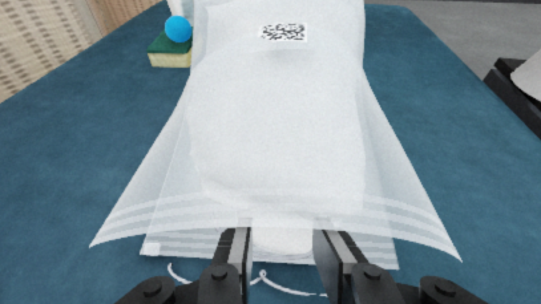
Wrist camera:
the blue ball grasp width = 4.2 centimetres.
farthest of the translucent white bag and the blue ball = The blue ball.
